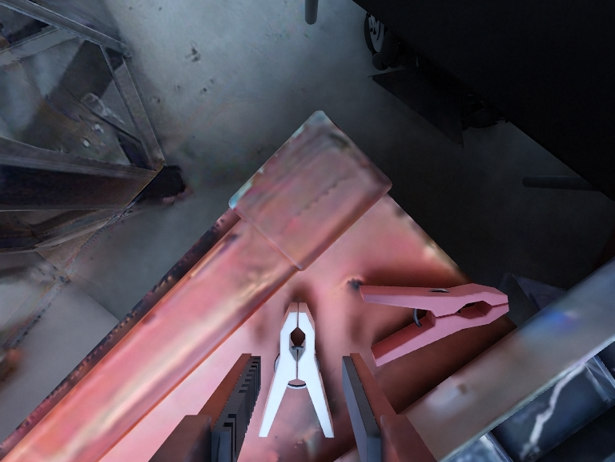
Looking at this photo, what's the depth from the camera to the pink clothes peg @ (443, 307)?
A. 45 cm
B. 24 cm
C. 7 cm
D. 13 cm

D

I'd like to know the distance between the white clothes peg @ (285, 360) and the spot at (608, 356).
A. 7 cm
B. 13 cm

B

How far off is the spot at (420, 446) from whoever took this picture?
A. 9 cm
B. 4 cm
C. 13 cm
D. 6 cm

D

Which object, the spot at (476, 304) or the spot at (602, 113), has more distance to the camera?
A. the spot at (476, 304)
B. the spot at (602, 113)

B

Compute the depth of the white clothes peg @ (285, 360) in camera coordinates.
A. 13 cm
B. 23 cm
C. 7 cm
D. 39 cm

A

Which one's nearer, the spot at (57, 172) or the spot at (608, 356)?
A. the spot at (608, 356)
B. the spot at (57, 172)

A

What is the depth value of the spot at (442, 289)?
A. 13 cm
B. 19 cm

A

